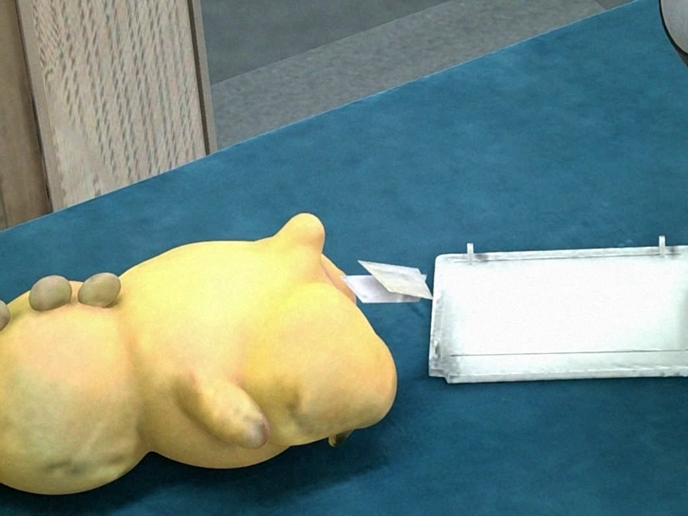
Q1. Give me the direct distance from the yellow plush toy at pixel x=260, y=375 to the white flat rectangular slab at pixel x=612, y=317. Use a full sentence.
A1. In the real scene, the yellow plush toy at pixel x=260, y=375 and the white flat rectangular slab at pixel x=612, y=317 are separated by 0.22 m, point to point.

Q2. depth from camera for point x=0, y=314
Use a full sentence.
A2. From the lens, point x=0, y=314 is about 1.23 m away.

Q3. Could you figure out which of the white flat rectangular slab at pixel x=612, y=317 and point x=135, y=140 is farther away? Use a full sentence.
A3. Ranking the white flat rectangular slab at pixel x=612, y=317 and point x=135, y=140 by depth, the farther comes out as point x=135, y=140.

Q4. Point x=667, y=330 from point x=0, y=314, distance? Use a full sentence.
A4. The Euclidean distance from point x=667, y=330 to point x=0, y=314 measures 0.35 m.

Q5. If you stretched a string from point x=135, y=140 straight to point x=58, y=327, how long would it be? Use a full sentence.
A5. The segment joining point x=135, y=140 and point x=58, y=327 has a length of 0.72 m.

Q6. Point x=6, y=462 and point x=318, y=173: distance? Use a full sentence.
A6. The estimated distance from point x=318, y=173 to point x=6, y=462 is 0.31 m.

